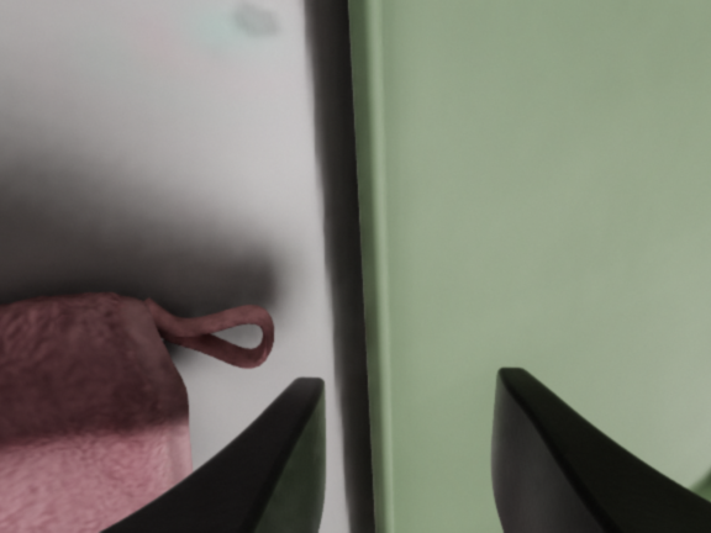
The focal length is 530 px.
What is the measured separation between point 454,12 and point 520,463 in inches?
3.79

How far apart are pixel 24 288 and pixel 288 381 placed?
6.5 centimetres

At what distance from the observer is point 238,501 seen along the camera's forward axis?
5.9 centimetres

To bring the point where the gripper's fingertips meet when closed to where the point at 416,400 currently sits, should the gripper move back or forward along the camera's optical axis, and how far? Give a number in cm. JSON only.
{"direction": "forward", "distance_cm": 6.5}

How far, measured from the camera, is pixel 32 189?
0.102 metres

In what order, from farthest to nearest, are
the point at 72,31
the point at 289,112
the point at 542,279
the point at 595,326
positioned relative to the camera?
the point at 595,326 → the point at 542,279 → the point at 289,112 → the point at 72,31

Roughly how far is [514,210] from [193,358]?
9.6 cm

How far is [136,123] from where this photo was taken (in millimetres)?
104

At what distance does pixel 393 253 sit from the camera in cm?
13.9

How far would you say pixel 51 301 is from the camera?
0.104m

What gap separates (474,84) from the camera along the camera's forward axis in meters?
0.129

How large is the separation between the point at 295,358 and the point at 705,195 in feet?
0.547

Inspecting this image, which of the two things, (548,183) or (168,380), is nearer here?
(168,380)

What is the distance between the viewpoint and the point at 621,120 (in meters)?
0.156

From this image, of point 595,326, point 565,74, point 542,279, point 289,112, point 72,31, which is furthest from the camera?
point 595,326

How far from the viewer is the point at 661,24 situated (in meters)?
0.147

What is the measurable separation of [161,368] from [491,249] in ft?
0.314

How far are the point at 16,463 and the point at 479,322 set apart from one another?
12.1 cm

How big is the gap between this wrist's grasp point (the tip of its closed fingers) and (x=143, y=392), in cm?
5.1

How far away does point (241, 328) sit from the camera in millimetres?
132

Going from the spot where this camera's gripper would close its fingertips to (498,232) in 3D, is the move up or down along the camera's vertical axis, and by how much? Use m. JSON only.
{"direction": "up", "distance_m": 0.041}

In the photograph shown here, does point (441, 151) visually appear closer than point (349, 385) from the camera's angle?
Yes

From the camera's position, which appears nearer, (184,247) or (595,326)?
(184,247)

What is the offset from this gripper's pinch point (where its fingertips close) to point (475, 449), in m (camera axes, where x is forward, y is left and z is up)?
(0.091, -0.034, -0.038)

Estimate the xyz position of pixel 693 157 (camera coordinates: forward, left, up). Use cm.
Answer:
(17.9, -12.1, 3.9)

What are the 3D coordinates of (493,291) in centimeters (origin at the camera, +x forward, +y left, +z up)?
(16.2, -4.3, -0.8)

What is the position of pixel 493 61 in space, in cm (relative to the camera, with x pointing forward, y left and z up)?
(12.8, -3.4, 5.1)
